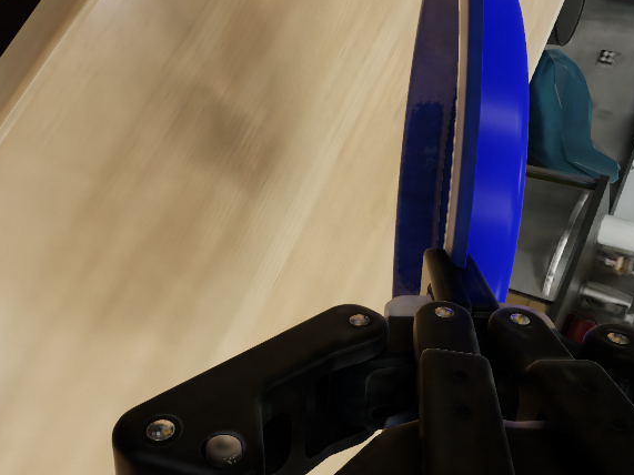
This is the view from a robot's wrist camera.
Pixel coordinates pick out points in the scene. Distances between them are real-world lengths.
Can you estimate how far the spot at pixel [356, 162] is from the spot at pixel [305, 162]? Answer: roughly 76 millimetres
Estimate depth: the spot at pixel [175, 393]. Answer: roughly 94 millimetres
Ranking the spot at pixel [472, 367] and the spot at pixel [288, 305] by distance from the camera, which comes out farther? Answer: the spot at pixel [288, 305]
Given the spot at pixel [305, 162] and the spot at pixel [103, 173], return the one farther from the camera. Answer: the spot at pixel [305, 162]
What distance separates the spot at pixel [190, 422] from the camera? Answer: roughly 87 millimetres
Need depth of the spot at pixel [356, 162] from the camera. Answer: roughly 508 millimetres
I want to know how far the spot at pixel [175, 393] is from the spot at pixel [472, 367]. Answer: roughly 48 millimetres
